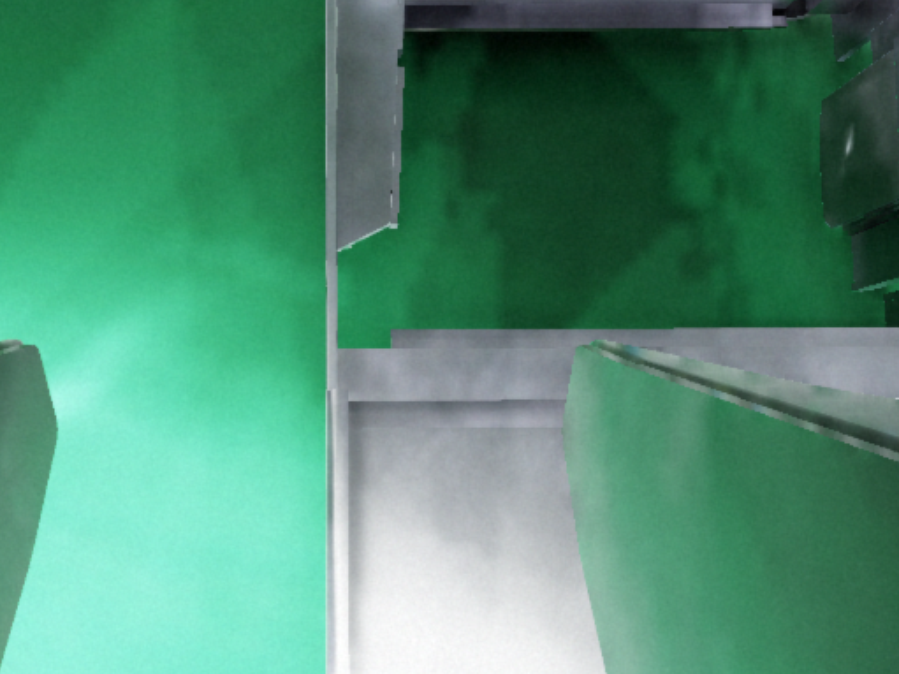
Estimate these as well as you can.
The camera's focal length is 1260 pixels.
- Along the gripper's pointing direction, how far is the fingertip plane from point [203, 595], in inches? Number only.
= 1
- How much more forward travel do the fingers need to be level with point [173, 590], in inches? Number only.
= 1
